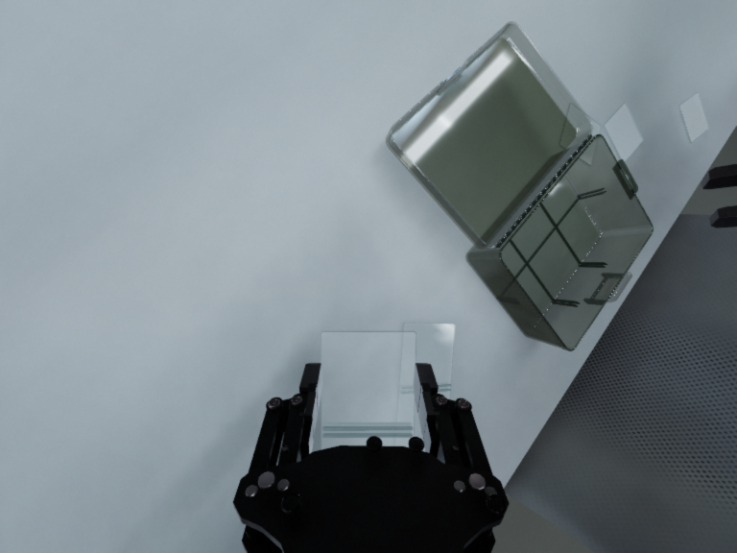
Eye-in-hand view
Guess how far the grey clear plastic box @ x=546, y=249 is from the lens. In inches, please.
It's 13.1 in away.
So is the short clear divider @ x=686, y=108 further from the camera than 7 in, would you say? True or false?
True.
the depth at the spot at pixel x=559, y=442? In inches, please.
About 13.6 in.
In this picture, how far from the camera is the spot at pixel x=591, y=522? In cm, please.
About 28.2 cm from the camera.
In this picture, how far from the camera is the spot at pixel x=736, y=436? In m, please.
Somewhere near 0.303 m.
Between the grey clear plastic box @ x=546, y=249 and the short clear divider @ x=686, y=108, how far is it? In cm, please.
Somewhere around 30.4 cm.
